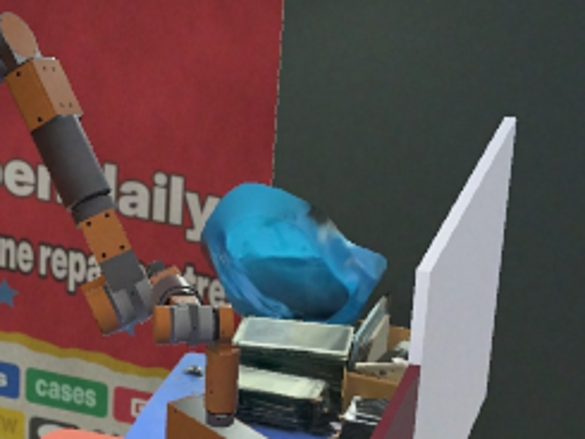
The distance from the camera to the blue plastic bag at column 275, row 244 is 3.68 meters.
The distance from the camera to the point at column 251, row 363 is 3.15 meters.
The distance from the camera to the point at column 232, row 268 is 3.58 meters.
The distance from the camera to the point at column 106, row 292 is 2.86 meters.
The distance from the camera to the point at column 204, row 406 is 2.63 meters.
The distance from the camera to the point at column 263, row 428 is 3.08 meters.
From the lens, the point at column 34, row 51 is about 2.95 meters away.
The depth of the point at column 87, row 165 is 2.89 meters.
